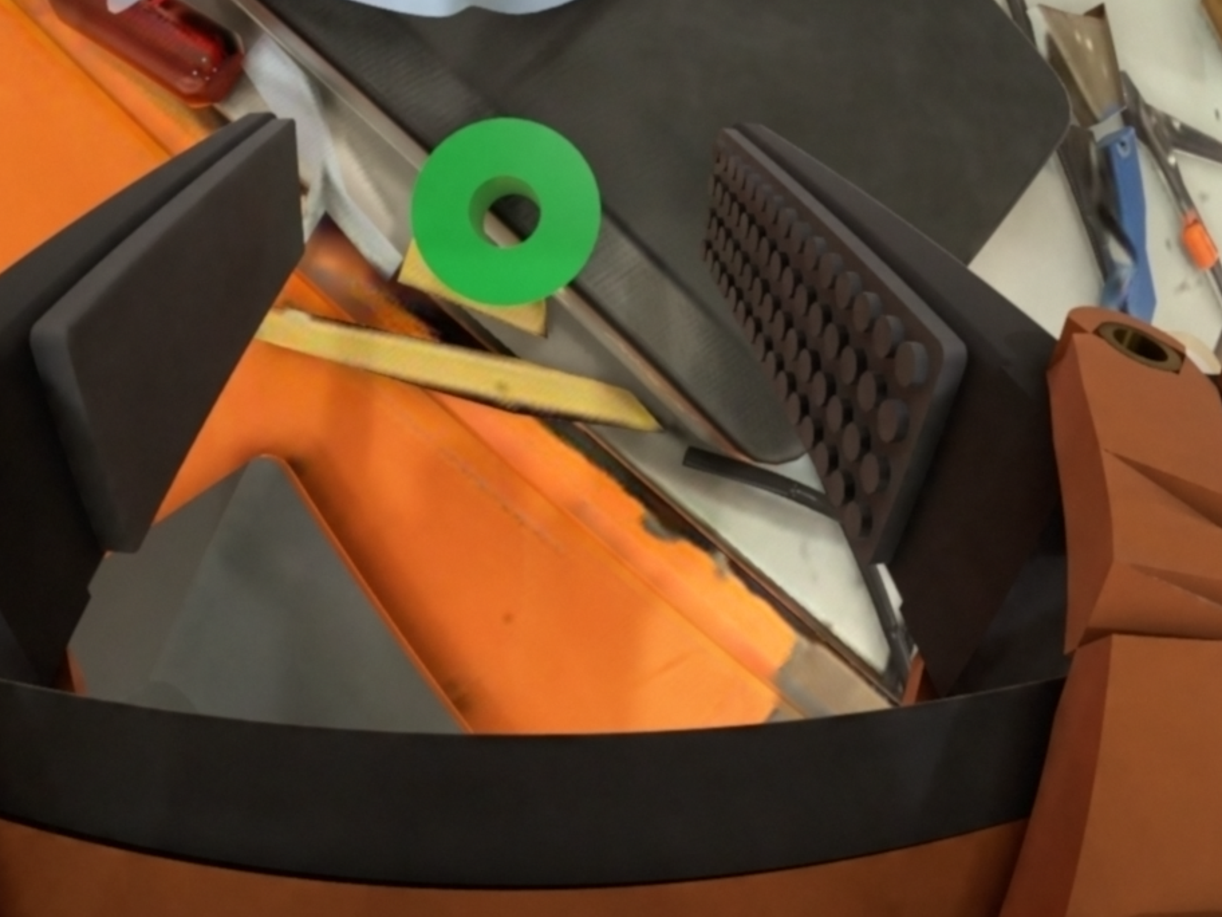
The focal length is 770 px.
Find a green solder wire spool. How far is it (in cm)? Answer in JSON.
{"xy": [441, 201], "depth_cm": 13.4}
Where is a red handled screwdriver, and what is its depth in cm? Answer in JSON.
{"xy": [204, 69], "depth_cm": 17.8}
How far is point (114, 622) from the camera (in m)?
0.17
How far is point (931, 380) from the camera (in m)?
0.05
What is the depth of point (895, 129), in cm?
16.7
